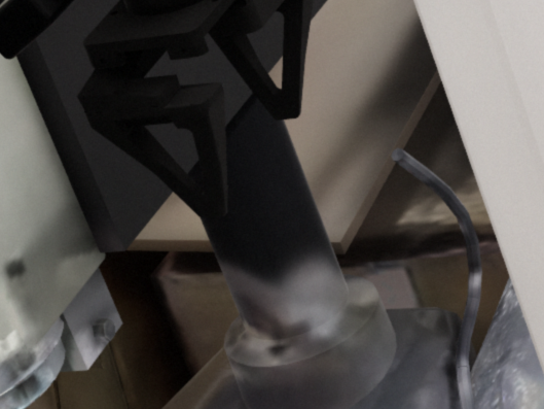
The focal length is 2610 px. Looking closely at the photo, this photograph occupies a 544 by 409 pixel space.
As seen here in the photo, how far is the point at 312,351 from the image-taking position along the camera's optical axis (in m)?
1.901

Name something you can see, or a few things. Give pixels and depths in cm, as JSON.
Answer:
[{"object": "cable", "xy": [460, 362], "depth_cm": 189.4}]

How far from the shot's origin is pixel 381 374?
6.327 ft

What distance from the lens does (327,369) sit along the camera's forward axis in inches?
74.98

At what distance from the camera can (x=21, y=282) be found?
151.4 centimetres

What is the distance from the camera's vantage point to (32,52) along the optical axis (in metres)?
1.524

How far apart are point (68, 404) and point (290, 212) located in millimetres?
903

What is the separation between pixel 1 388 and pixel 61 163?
14.3 centimetres

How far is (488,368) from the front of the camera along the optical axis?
1898 mm

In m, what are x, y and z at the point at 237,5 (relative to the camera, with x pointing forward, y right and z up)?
(1.238, -0.017, 0.094)

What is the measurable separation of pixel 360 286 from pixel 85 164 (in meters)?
0.446

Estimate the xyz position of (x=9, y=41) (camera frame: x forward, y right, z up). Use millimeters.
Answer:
(1282, -129, 80)

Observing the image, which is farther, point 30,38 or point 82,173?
point 82,173

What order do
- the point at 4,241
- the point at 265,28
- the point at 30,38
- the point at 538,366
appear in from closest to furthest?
the point at 30,38 → the point at 4,241 → the point at 265,28 → the point at 538,366

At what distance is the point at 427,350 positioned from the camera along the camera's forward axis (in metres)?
1.936

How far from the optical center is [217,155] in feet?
4.010

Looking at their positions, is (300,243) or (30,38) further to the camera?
(300,243)

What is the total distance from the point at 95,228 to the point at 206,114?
395mm
